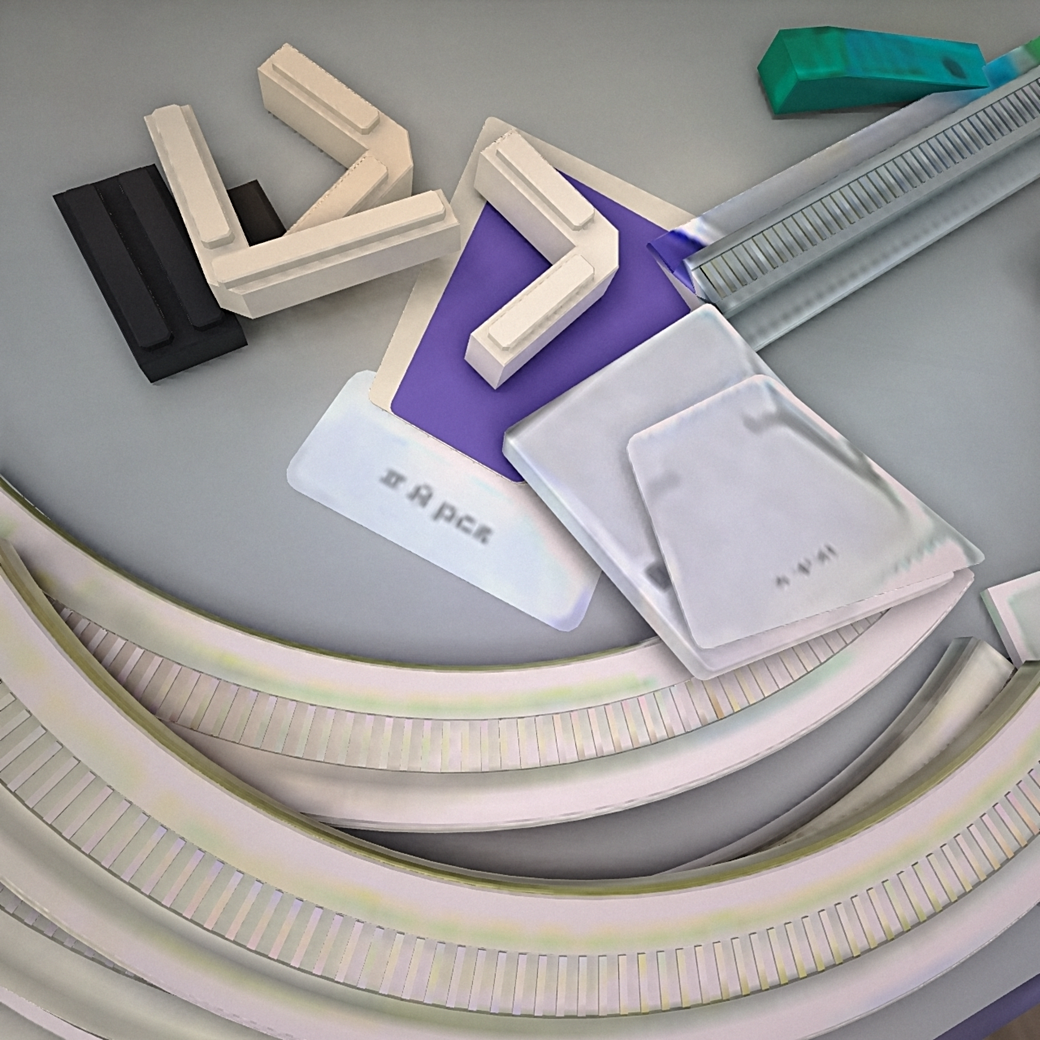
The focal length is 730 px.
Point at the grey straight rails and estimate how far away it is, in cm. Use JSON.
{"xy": [801, 263], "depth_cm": 14.1}
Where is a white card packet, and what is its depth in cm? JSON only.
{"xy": [788, 506], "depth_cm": 12.0}
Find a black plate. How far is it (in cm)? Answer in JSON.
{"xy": [168, 279], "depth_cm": 11.8}
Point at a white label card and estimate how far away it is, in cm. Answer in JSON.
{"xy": [451, 528], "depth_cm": 12.4}
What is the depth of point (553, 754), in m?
0.113
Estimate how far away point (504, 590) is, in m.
0.124
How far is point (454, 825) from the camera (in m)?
0.107
